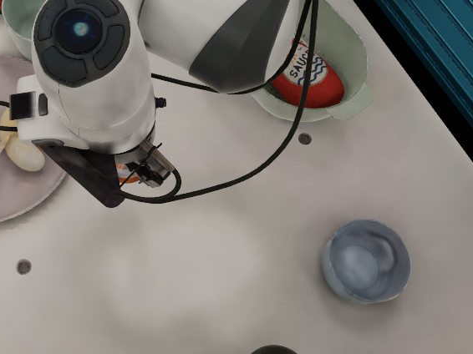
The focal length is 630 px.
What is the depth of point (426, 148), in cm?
95.6
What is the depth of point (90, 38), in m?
0.430
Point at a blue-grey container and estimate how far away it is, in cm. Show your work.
Pixel: (386, 263)
Edge pixels: (335, 232), (398, 295)
Size in the image = √((398 - 335)² + (295 - 232)²) = 89 px
True size ≈ 11.3 cm
Depth = focal length · true size / size in the image = 630 · 11.3 / 89 = 80.0 cm
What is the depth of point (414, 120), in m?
0.973
